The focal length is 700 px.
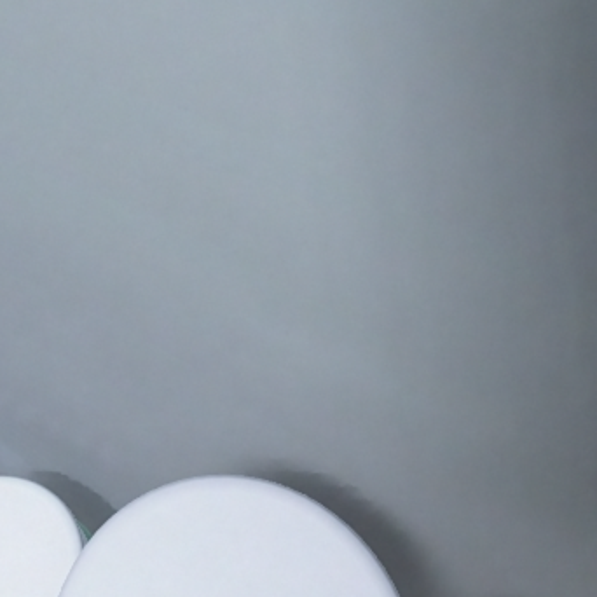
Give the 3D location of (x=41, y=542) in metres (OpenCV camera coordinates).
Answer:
(-0.064, 0.064, 0.160)

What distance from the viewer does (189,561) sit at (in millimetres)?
87

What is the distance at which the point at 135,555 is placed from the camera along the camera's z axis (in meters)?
0.085

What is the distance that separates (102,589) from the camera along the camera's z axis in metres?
0.082

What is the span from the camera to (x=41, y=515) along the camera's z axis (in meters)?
0.164

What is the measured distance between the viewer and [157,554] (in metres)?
0.086

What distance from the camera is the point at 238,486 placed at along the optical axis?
94 millimetres

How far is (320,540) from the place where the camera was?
9.1 cm

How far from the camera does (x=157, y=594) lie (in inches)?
3.29

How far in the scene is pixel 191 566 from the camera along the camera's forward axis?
86 millimetres
